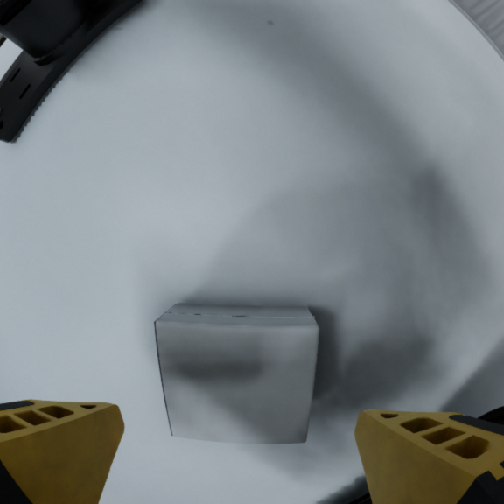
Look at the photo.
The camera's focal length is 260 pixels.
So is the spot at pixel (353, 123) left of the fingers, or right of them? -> Right.
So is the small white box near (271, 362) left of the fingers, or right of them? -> Right.
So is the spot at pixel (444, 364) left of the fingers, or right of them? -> Right.
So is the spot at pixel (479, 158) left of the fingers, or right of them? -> Right.
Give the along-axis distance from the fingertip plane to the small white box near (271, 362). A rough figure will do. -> 3 cm.
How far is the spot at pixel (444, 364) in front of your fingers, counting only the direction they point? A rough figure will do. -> 6 cm.
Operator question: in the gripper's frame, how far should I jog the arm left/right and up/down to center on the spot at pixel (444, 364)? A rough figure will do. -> Right: 14 cm, down: 2 cm.
